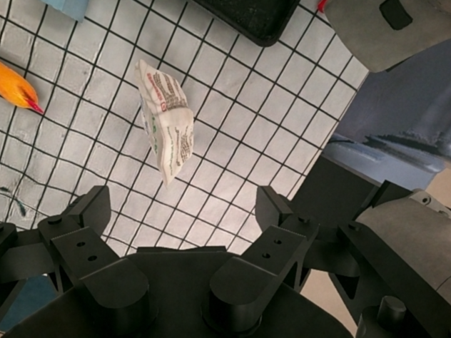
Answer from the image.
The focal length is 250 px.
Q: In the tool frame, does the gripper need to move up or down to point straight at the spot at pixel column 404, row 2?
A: It's up in the gripper's frame.
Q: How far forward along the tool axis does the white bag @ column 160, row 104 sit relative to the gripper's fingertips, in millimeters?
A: Approximately 90mm.
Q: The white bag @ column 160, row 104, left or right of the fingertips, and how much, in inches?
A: 0.8in left, roughly.
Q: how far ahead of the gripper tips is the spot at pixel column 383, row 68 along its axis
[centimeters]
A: Something like 4.6cm.
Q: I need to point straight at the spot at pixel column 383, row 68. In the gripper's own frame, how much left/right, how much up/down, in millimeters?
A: Move 143mm right and 76mm up.
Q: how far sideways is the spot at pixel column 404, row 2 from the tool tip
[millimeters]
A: 133mm right, approximately.
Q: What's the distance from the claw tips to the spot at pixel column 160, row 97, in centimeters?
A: It's 11.0cm.
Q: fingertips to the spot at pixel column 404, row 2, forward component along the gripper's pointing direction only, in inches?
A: Looks like 1.0in.
